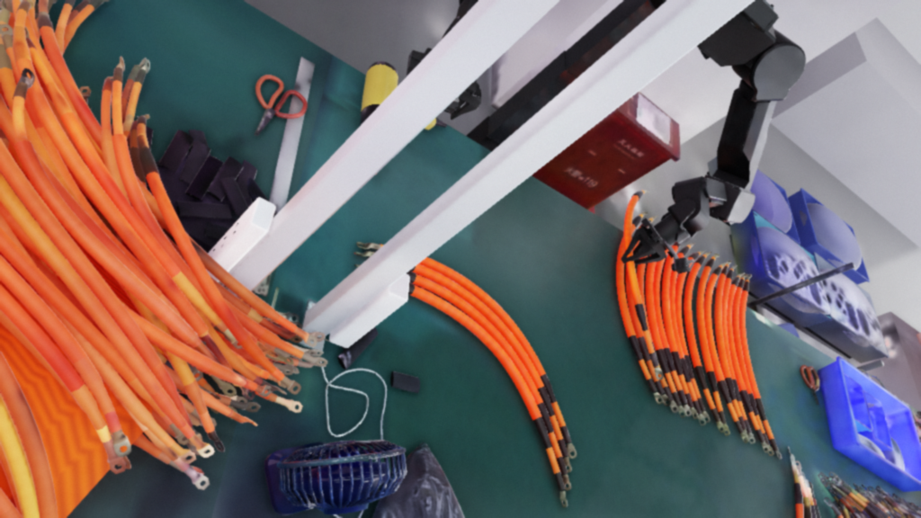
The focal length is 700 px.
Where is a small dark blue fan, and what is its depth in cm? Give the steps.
Position in the image: (332, 471)
Opposite edges: (334, 442), (337, 514)
Size in pixels = sqrt((337 - 334)^2 + (514 - 442)^2) = 72 px
True size: about 8.7 cm
Depth = focal length * true size / size in pixels = 700 * 8.7 / 72 = 84.6 cm
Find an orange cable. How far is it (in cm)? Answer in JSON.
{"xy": [691, 392], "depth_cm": 167.9}
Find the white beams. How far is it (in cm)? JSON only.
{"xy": [593, 102], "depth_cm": 69.4}
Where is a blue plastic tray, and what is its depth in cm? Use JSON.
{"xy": [875, 423], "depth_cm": 222.7}
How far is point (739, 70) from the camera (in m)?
1.55
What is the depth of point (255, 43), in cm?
130.1
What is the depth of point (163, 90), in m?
1.13
